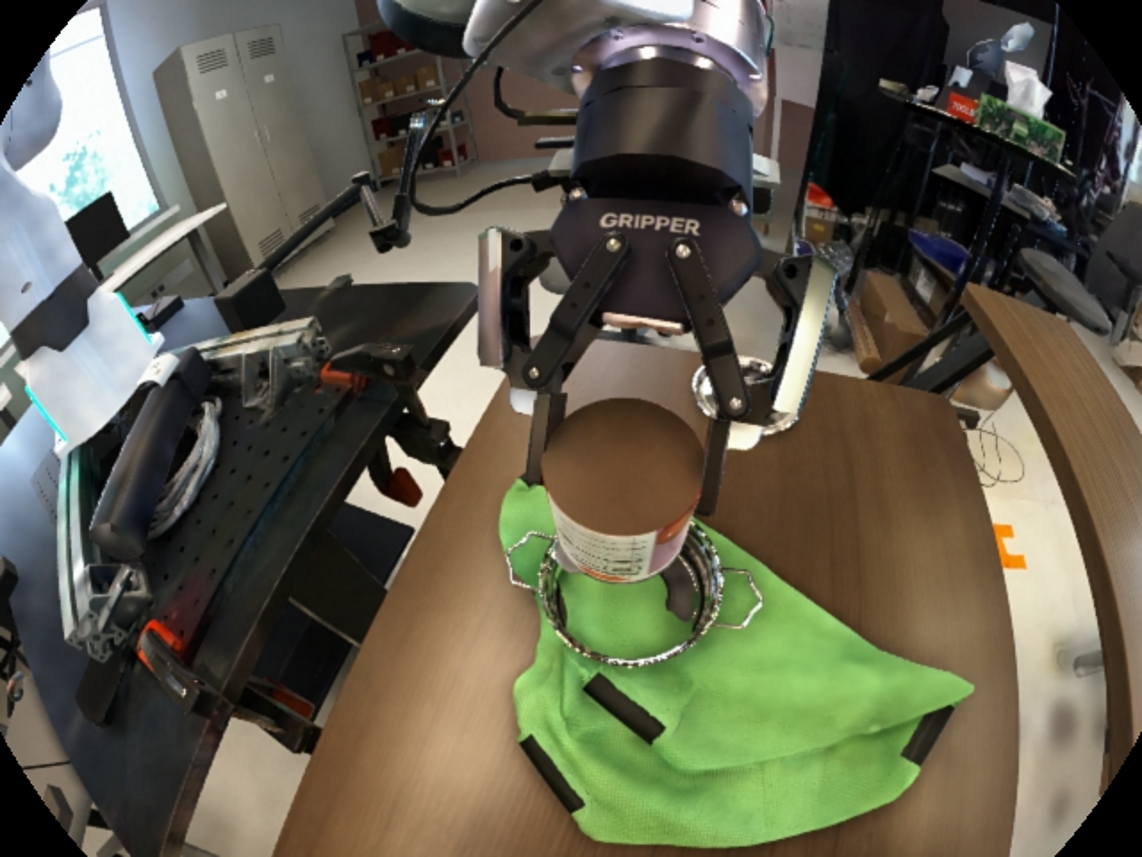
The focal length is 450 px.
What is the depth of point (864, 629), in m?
0.216
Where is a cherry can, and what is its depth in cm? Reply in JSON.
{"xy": [648, 482], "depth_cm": 16.3}
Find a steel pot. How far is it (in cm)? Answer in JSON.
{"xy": [707, 581], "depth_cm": 23.6}
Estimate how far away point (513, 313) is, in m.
0.192
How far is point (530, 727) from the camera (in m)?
0.197
